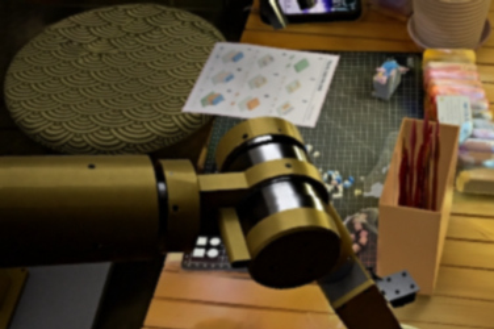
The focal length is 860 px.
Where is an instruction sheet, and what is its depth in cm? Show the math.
Position in the image: (268, 91)
Opposite edges: (199, 75), (327, 91)
Size in pixels = √((327 − 199)² + (91 − 75)²) = 129 px
Actual size ≈ 19.8 cm
Depth = focal length × actual size / size in pixels = 860 × 19.8 / 129 = 132.0 cm
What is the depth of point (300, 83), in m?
1.281
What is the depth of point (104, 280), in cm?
136.8
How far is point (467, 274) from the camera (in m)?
1.045
